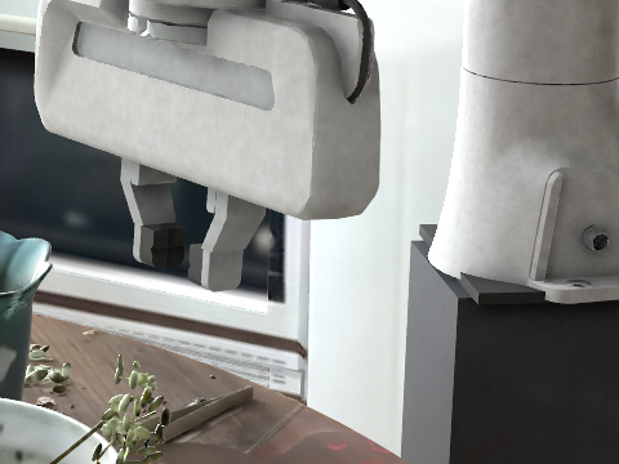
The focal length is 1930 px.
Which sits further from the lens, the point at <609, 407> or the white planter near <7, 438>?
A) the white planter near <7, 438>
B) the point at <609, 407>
B
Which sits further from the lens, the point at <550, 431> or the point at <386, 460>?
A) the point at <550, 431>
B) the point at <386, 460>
A
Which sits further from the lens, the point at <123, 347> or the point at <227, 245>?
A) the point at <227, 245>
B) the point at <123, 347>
B
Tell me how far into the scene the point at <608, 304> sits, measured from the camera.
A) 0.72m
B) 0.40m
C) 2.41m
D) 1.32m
D
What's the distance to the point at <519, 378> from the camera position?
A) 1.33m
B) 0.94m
A
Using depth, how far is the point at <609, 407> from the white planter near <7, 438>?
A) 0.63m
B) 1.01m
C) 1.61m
A
